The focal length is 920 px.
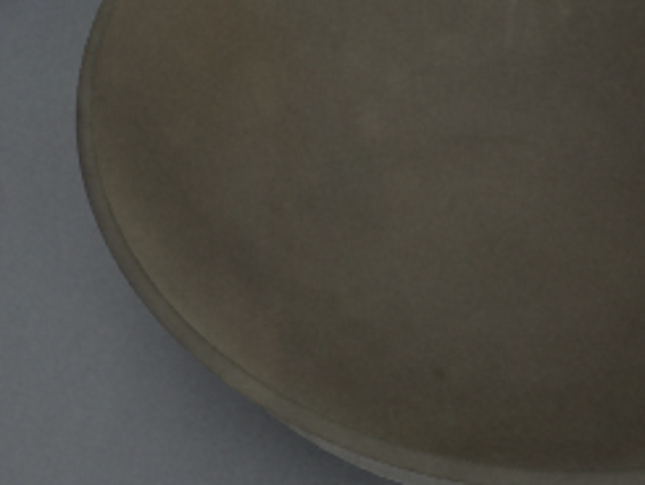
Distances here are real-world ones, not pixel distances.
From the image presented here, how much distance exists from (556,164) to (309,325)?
0.073 meters

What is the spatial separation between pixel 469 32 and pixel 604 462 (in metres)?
0.109

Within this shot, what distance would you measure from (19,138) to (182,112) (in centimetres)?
8.1

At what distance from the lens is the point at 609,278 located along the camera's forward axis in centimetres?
20.8

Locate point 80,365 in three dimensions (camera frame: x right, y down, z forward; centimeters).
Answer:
(-5.6, 2.8, 21.1)

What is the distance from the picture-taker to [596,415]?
0.611 ft

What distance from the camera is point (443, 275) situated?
0.212m

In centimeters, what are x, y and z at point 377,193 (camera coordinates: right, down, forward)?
(1.3, -1.2, 22.4)

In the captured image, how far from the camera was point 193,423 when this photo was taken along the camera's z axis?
0.663ft

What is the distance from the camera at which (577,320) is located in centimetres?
20.4

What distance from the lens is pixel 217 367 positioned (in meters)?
0.126

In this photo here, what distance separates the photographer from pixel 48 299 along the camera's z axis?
0.221 metres

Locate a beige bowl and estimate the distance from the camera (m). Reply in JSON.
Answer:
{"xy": [567, 262], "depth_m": 0.211}

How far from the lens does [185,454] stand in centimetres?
19.8
